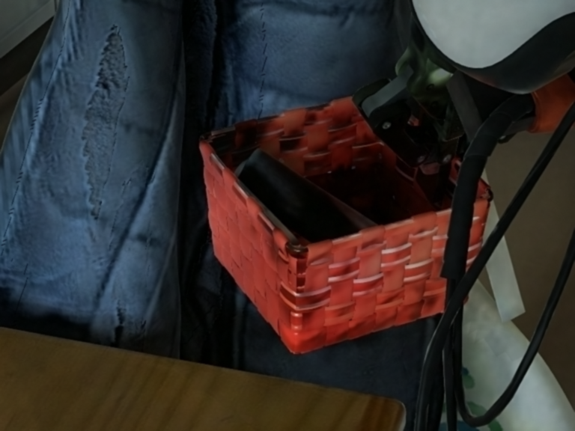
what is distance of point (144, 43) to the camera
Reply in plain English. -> Looks like 1.197 metres.
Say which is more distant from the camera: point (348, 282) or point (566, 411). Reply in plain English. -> That's point (566, 411).
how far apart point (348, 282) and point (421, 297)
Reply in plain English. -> That's roughly 0.058 metres.
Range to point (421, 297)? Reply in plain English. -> Somewhere near 1.114 metres.
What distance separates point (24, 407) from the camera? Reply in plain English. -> I'd estimate 1.171 metres.
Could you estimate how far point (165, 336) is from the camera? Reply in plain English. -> Point (165, 336) sits about 1.270 metres away.
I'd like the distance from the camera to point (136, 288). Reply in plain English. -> About 1.246 metres.
